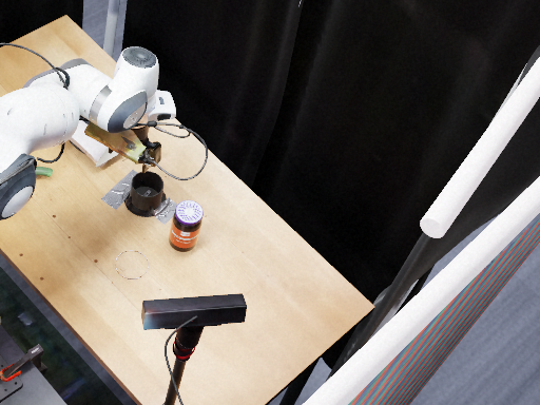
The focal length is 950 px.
Can you see whether the point at (484, 341) or the black cup holder located at (132, 184) is farther from the camera? Answer in a sentence.

Of the two, the point at (484, 341) and the black cup holder located at (132, 184), the farther is the point at (484, 341).

What's the depth of the point at (209, 280) in this frame? Answer in a sentence.

The range from the camera to the point at (209, 280) is 227 cm.

How far away does the dark jar located at (187, 235) sit from the point where this was shot? Answer in a sentence.

The depth of the dark jar located at (187, 235) is 223 cm.

Determine whether the point at (78, 82) or the point at (74, 385) is closer to the camera. Answer in a sentence.

The point at (78, 82) and the point at (74, 385) differ in depth, and the closer of them is the point at (78, 82).

How much farther away does the point at (314, 13) sit than the point at (199, 382)? Answer in a sentence.

Seen from the camera, the point at (314, 13) lies further off than the point at (199, 382) by about 34 cm.

In this image, is the point at (226, 83) over 200 cm away from the camera? Answer yes or no.

yes

Roughly how far is the dark jar located at (187, 235) from the black cup holder located at (132, 184) in the actual scene? Answer in a sentence.

The estimated distance from the black cup holder located at (132, 184) to the dark jar located at (187, 235) is 20 cm.

how far between the point at (226, 83) and the point at (74, 385)
Answer in a sentence.

The estimated distance from the point at (74, 385) to the point at (226, 83) is 106 cm.

